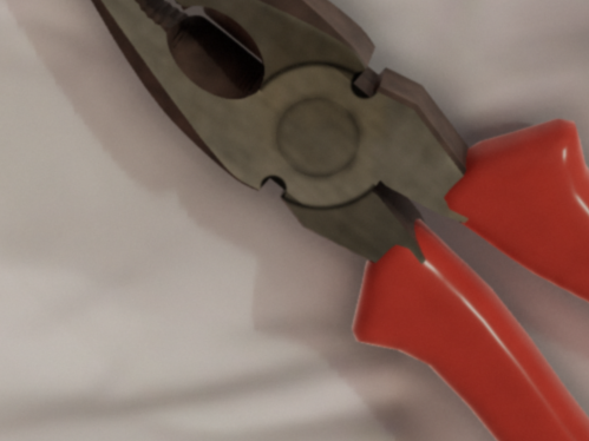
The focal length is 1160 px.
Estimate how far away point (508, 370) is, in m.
0.203
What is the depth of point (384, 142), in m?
0.190
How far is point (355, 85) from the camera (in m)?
0.187
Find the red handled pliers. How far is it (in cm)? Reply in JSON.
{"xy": [387, 132], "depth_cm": 18.9}
